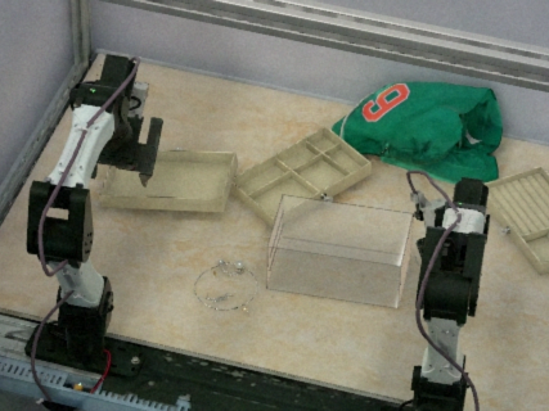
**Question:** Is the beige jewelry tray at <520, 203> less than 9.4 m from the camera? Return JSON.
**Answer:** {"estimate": true}

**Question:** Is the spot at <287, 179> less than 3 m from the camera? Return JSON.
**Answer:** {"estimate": false}

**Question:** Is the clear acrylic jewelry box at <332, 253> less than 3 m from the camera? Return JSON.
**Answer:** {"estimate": false}

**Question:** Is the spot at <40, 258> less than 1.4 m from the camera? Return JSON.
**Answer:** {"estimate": false}

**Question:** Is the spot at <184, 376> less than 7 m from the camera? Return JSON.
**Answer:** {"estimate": true}

